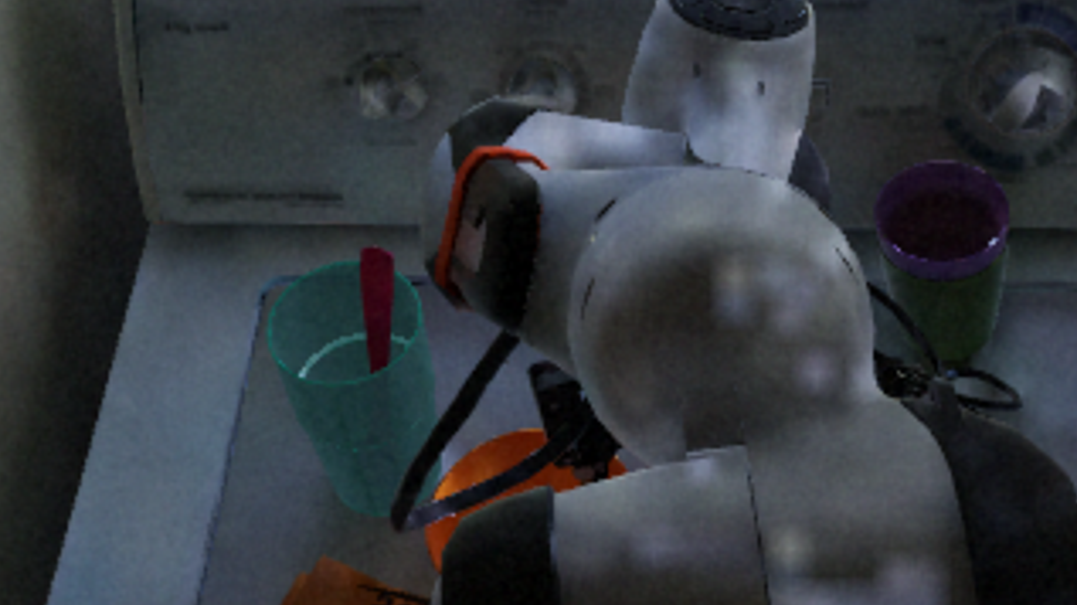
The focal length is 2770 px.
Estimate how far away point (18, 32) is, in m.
1.740
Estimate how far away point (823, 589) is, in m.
0.841
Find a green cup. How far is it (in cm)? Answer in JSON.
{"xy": [976, 307], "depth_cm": 157.3}
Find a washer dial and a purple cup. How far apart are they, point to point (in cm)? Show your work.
Washer dial: pixel (1014, 90), depth ≈ 159.4 cm
Purple cup: pixel (912, 229), depth ≈ 161.6 cm
Offset across the image ≈ 9.9 cm
Depth offset = 161.6 - 159.4 = 2.2 cm
Straight-line distance = sqrt(offset across the image^2 + depth offset^2) = sqrt(9.9^2 + 2.2^2) = 10.1 cm
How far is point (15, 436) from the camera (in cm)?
173.1
